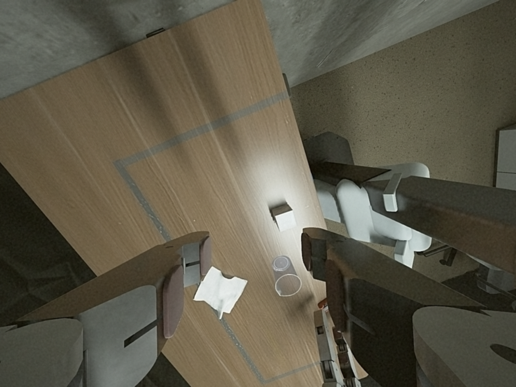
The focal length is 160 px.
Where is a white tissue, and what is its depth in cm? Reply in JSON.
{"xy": [208, 289], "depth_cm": 53.1}
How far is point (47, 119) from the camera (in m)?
0.37
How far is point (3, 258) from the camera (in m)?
0.36
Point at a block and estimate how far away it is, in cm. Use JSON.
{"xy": [287, 221], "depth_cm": 44.0}
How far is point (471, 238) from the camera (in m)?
0.34
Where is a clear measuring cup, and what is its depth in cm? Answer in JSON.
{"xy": [281, 266], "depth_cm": 47.2}
